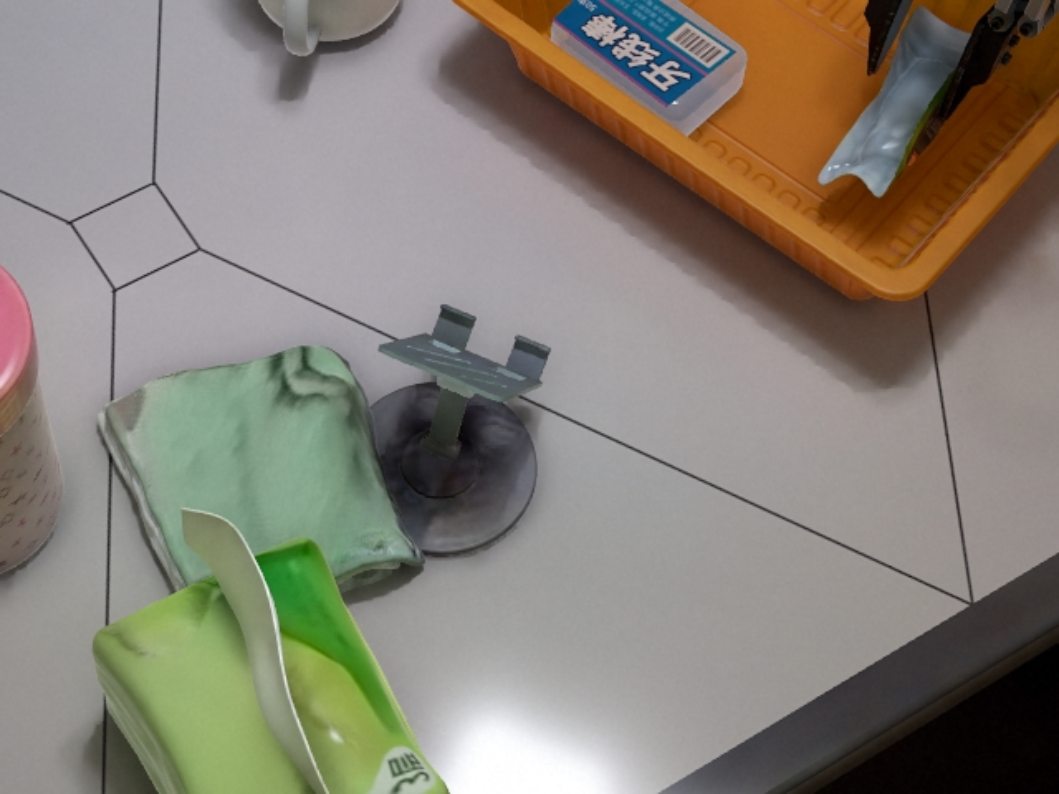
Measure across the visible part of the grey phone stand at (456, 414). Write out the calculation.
Physical size ≈ 10.3 cm
Edges: (441, 555), (467, 312)
Size in pixels = √((467 − 441)² + (555 − 312)²) = 244 px
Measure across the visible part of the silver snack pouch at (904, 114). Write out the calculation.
Physical size ≈ 3.2 cm
Edges: (875, 97), (938, 133)
Size in pixels = √((938 − 875)² + (133 − 97)²) = 73 px
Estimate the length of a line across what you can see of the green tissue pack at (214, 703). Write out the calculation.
Physical size ≈ 10.0 cm
Edges: (132, 747), (358, 627)
Size in pixels = √((358 − 132)² + (747 − 627)²) = 256 px
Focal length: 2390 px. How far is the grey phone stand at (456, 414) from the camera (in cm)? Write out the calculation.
Distance from the camera = focal length × physical size / size in pixels = 2390 × 10.3 / 244 = 100.9 cm
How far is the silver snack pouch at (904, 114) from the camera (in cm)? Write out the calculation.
Distance from the camera = focal length × physical size / size in pixels = 2390 × 3.2 / 73 = 104.8 cm
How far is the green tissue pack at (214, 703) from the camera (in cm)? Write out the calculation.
Distance from the camera = focal length × physical size / size in pixels = 2390 × 10.0 / 256 = 93.4 cm
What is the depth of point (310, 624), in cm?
88.8
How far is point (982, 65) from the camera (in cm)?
102.8
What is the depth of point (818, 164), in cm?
110.1
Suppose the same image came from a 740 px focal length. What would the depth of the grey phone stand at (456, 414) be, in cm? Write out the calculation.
Distance from the camera = focal length × physical size / size in pixels = 740 × 10.3 / 244 = 31.2 cm
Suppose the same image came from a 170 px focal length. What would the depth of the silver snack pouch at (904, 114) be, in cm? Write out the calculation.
Distance from the camera = focal length × physical size / size in pixels = 170 × 3.2 / 73 = 7.5 cm
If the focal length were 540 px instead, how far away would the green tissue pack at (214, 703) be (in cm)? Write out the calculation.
Distance from the camera = focal length × physical size / size in pixels = 540 × 10.0 / 256 = 21.1 cm
